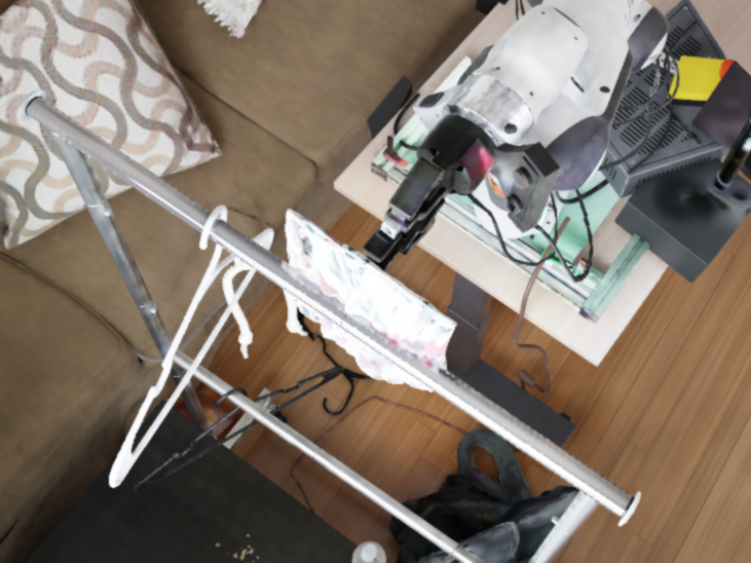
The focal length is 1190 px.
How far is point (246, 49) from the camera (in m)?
2.738
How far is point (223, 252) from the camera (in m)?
2.515
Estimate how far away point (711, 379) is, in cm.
297.8
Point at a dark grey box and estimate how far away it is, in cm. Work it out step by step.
Position in the image: (691, 200)
Edge pixels: (650, 177), (728, 239)
Span in the image = √((728 − 650)² + (239 − 177)²) = 100 px
Physical span ≈ 18.6 cm
Distance = focal length × physical span / span in the image = 1190 × 18.6 / 100 = 221.3 cm
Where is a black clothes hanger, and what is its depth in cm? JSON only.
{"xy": [152, 481], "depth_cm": 207.0}
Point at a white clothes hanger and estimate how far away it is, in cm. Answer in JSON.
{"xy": [116, 479], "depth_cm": 123.5}
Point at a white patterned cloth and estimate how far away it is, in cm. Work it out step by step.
Position in the image: (315, 256)
Edge pixels: (285, 233), (446, 349)
Span in the image = √((446 − 285)² + (349 − 233)²) = 198 px
Physical span ≈ 19.9 cm
Distance = focal length × physical span / span in the image = 1190 × 19.9 / 198 = 119.6 cm
